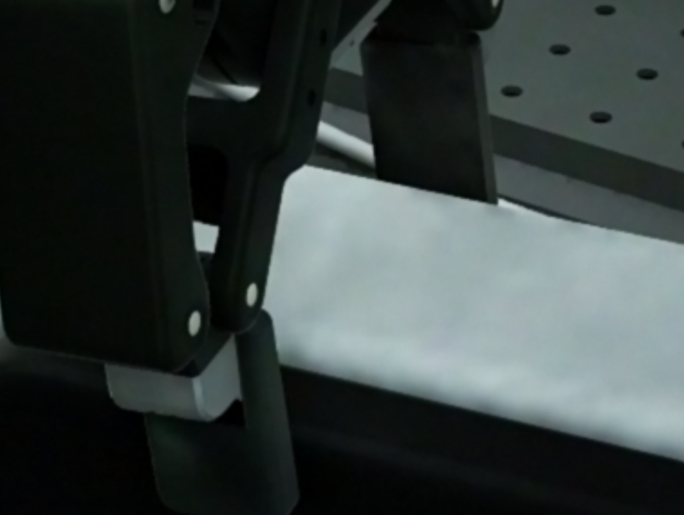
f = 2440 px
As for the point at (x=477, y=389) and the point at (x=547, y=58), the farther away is the point at (x=547, y=58).
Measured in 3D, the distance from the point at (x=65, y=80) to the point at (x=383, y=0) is 87 millimetres.
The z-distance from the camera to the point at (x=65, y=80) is 318 millimetres.
